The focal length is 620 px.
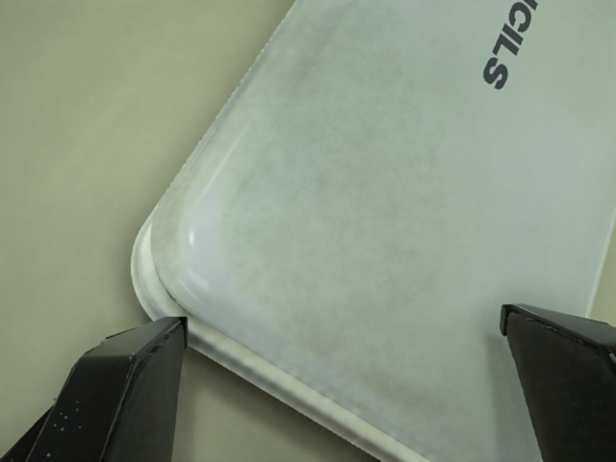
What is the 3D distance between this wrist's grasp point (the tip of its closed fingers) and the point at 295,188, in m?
0.024

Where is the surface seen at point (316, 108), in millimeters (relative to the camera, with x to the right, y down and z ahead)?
(1, -22, 112)

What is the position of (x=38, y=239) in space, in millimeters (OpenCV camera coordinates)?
(-51, 2, 119)

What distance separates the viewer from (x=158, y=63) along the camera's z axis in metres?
0.140

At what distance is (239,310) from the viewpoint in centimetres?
9.8

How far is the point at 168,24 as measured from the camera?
0.144m

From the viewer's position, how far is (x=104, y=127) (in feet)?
0.428

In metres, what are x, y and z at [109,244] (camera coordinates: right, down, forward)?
(-0.040, 0.003, 0.124)

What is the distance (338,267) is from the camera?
0.106 m

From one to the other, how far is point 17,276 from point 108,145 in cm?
3.2

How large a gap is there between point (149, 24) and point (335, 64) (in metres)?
0.051

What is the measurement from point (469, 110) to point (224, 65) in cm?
5.8

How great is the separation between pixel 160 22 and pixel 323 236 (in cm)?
7.1

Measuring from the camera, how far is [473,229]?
0.120m

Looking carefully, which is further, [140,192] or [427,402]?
[140,192]

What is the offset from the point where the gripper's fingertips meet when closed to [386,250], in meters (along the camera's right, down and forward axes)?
(0.007, -0.012, 0.005)

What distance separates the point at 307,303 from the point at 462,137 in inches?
1.94

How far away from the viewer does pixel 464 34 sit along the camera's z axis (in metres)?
0.133

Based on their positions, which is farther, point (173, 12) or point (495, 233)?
point (173, 12)

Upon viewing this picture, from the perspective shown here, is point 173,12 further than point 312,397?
Yes

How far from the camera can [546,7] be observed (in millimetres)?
147

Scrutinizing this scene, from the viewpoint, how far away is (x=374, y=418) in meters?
0.105

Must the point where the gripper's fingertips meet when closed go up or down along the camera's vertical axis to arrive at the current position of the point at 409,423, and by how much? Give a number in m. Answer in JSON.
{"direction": "down", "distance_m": 0.017}

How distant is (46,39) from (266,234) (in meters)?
0.069

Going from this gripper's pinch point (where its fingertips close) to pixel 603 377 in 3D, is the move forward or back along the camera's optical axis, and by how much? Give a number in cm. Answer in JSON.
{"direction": "back", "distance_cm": 3.2}
